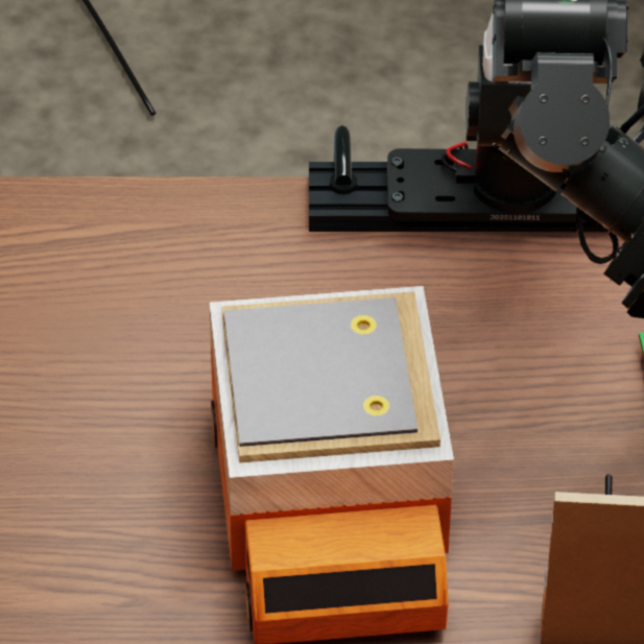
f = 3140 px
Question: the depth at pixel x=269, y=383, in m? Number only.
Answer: 2.20

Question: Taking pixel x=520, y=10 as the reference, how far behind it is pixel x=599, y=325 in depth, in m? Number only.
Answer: 0.37

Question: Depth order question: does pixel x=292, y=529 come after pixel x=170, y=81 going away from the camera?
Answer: no

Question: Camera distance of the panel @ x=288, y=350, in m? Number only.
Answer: 2.23

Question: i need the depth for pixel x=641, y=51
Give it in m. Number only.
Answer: 3.70

